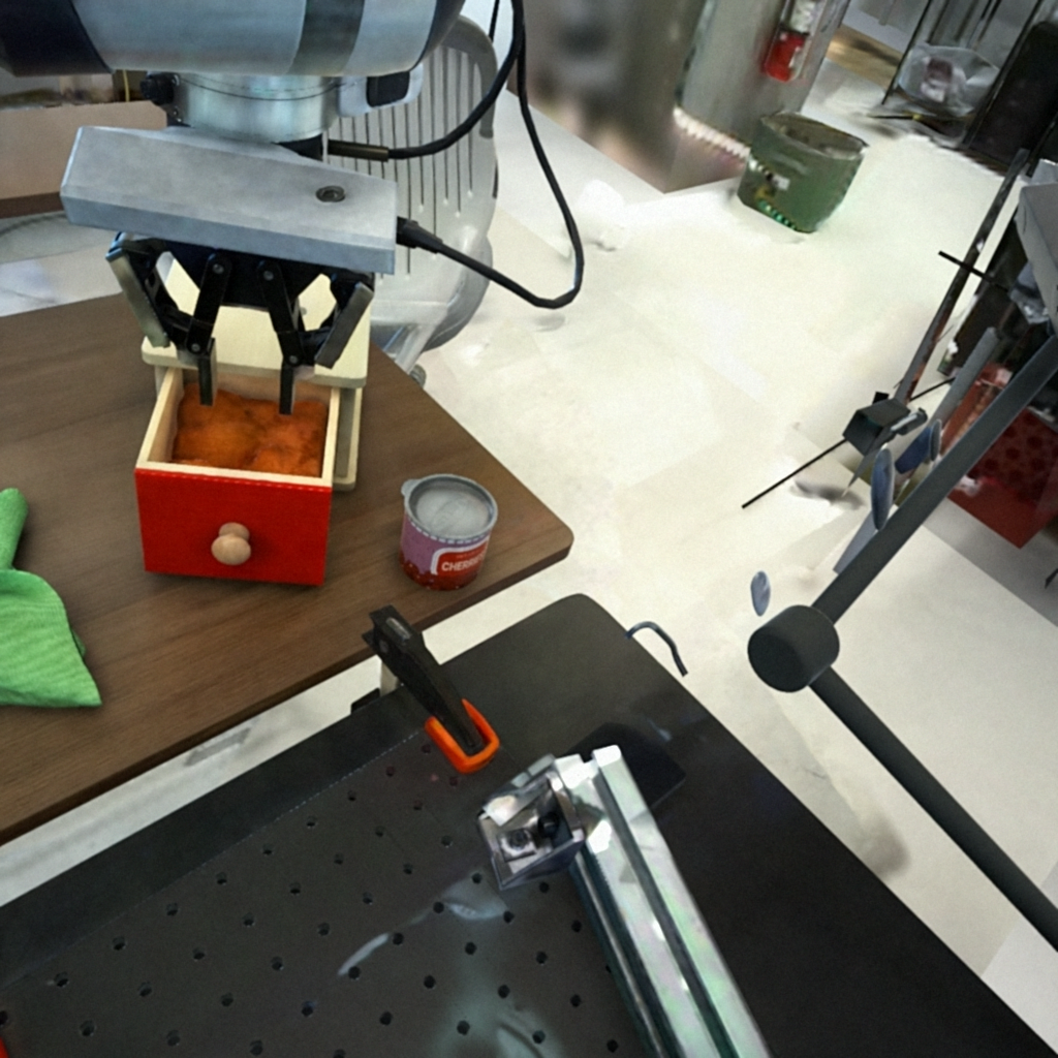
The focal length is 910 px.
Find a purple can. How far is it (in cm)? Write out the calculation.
Pixel: (418, 564)
Edges: (400, 545), (482, 564)
Size in pixels = sqrt((482 - 400)^2 + (564 - 545)^2) = 84 px
Actual size ≈ 6.0 cm
Depth = focal length * actual size / size in pixels = 910 * 6.0 / 84 = 65.0 cm
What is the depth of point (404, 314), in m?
1.264
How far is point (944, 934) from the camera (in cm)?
134.9
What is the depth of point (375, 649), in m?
0.544
